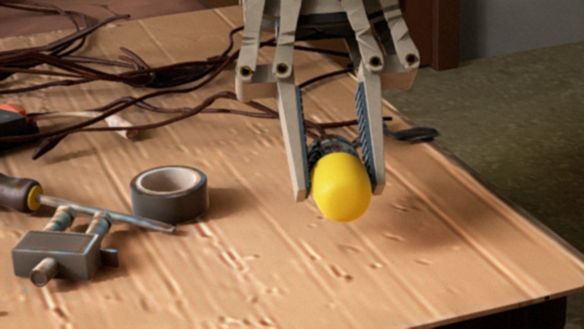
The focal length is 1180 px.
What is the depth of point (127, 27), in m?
0.970
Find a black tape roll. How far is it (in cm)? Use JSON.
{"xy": [155, 185], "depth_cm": 65.7}
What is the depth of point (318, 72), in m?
0.848
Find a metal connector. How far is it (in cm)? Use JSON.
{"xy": [37, 254], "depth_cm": 57.7}
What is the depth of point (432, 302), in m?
0.548
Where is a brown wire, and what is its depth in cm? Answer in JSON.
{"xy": [207, 102], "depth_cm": 70.7}
